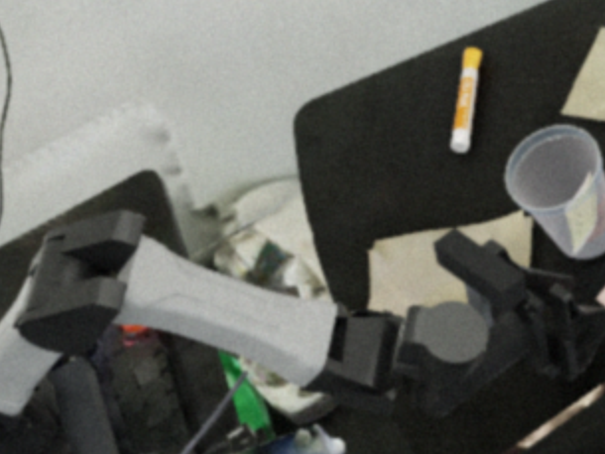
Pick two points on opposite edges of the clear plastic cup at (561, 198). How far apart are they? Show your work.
Actual size: about 8.4 cm
Endpoints: (537, 221), (602, 161)
Size in pixels = sqrt((602 - 537)^2 + (221 - 161)^2) = 88 px
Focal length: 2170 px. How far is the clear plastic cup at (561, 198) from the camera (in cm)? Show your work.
Distance from the camera = focal length * actual size / size in pixels = 2170 * 8.4 / 88 = 207.1 cm
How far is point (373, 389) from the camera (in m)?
1.85
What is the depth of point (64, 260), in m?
1.82
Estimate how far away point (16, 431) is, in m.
2.09
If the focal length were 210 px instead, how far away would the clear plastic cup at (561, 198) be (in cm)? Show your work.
Distance from the camera = focal length * actual size / size in pixels = 210 * 8.4 / 88 = 20.0 cm
